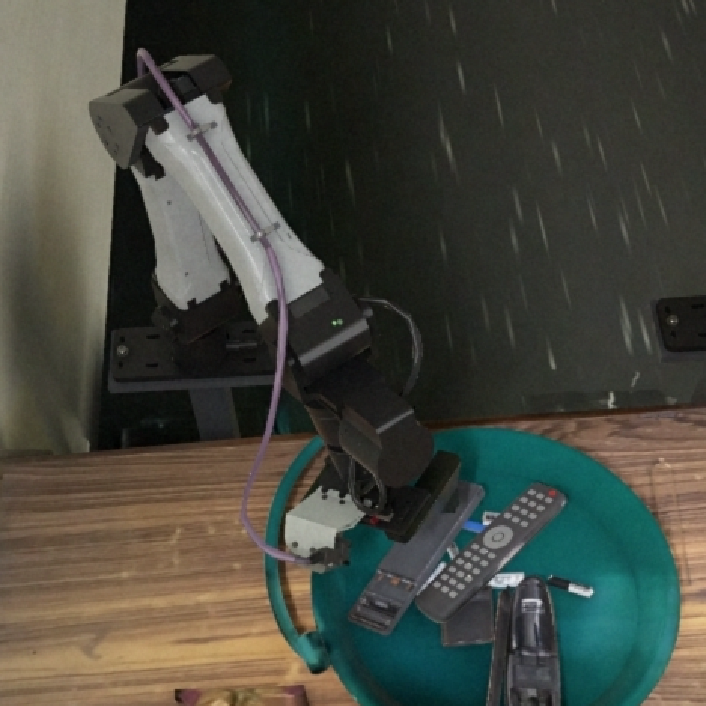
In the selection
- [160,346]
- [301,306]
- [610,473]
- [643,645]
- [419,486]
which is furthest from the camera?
[160,346]

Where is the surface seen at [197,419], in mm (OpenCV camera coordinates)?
(-187, 80, 1457)

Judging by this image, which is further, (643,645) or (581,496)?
(581,496)

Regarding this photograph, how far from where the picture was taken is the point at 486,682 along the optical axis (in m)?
1.161

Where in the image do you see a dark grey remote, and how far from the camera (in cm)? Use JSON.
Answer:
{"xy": [389, 584], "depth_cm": 119.9}

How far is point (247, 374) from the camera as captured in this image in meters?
1.359

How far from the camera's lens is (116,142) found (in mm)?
1042

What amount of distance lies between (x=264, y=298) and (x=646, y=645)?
1.690 feet

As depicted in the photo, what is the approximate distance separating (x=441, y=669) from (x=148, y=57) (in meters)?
0.625

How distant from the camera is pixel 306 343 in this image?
0.974 m

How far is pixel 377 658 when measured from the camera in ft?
3.853

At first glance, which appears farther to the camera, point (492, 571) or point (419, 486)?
point (492, 571)

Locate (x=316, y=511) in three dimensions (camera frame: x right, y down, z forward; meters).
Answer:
(-0.032, 0.140, 1.072)

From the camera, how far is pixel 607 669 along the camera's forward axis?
116.8cm

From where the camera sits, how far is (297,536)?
1.067 meters

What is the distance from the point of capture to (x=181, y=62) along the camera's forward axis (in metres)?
1.036

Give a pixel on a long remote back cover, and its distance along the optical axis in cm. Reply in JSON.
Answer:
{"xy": [502, 620], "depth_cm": 117.8}

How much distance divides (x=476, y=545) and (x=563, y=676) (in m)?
0.152

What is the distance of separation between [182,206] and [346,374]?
0.245 metres
